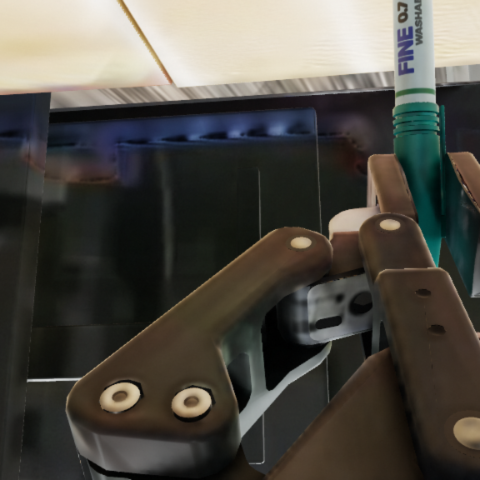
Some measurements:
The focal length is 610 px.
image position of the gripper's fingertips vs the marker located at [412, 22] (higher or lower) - lower
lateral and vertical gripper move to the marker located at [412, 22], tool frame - 3mm to the left, then 39mm up
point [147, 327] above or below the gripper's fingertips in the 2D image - below
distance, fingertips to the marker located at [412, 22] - 42mm
